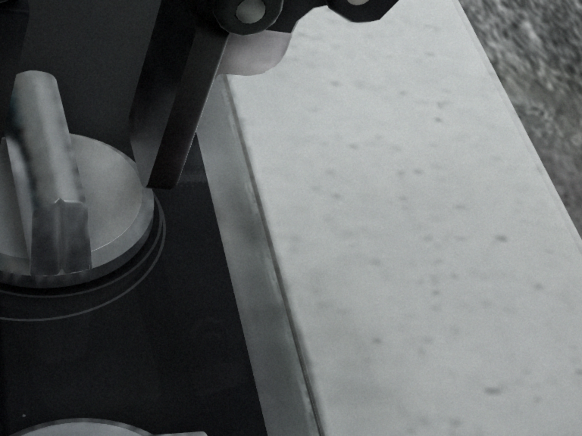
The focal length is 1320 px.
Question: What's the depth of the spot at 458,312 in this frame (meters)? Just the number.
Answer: 0.260

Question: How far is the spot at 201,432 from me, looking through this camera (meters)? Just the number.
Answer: 0.199

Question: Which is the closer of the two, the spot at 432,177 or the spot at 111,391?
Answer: spot at 111,391

